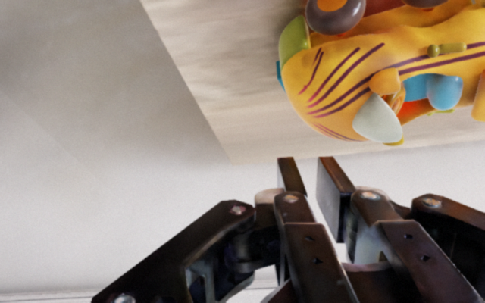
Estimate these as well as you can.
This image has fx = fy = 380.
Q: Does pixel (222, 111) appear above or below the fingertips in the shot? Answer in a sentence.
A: Pixel (222, 111) appears above the fingertips in the shot.
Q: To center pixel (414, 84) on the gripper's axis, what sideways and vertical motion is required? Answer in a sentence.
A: It's 0.063 meters right and 0.035 meters up in the gripper's frame.
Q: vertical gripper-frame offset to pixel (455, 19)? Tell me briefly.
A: About 0.068 meters up.
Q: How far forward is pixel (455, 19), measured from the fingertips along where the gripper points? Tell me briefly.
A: That'd be 0.024 meters.
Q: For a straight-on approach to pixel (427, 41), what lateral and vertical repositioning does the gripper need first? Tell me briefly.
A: 0.058 meters right and 0.058 meters up, roughly.
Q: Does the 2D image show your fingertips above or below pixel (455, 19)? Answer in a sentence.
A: The fingertips appear below pixel (455, 19) in the 2D image.
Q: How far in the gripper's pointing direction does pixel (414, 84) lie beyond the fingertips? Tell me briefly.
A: About 0.038 meters, forward only.
